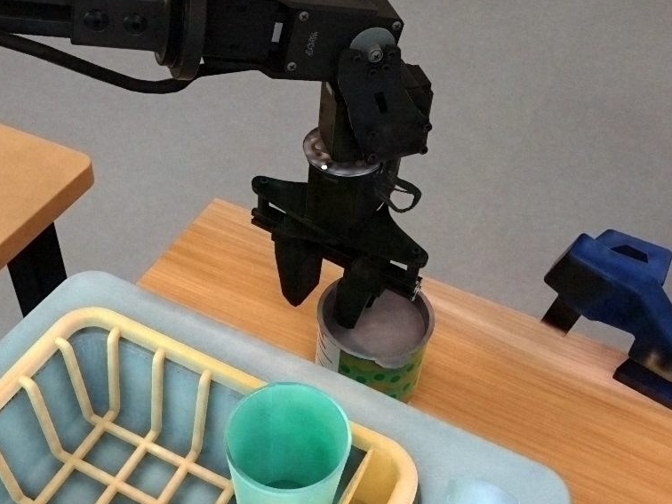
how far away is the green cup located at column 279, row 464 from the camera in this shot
355mm
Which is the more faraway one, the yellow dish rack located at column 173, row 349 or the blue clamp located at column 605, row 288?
The blue clamp
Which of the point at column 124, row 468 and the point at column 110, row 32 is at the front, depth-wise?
The point at column 110, row 32
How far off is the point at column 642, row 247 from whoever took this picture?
472mm
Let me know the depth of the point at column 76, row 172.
639mm
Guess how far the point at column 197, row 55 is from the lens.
290mm
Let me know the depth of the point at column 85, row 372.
393mm
